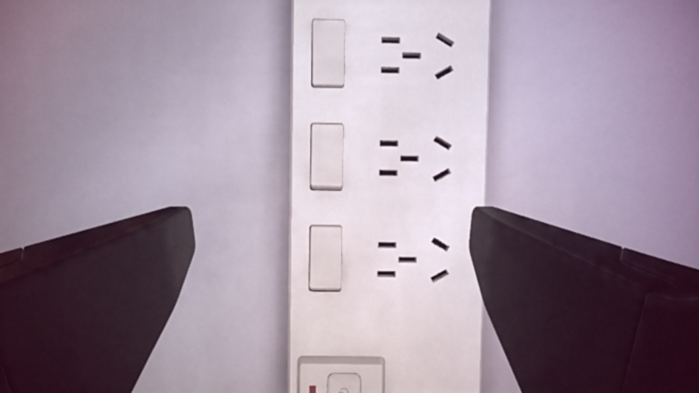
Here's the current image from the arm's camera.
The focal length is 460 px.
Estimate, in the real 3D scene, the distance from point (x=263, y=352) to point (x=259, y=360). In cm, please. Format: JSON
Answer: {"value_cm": 0.5}
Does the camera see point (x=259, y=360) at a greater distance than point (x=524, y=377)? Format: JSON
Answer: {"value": true}
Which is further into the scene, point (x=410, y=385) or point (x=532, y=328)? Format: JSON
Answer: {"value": "point (x=410, y=385)"}
